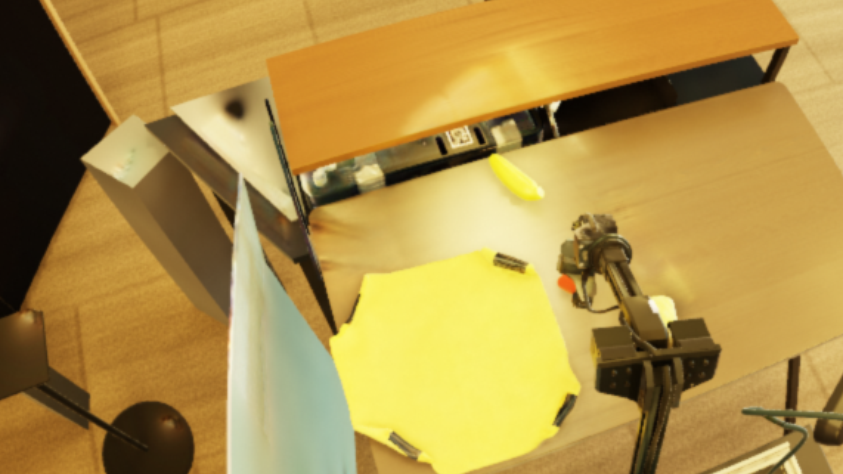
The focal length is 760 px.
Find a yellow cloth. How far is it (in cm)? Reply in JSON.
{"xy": [476, 362], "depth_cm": 99.1}
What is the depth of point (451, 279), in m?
1.046
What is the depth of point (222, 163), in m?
1.167
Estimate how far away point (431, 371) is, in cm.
98.4
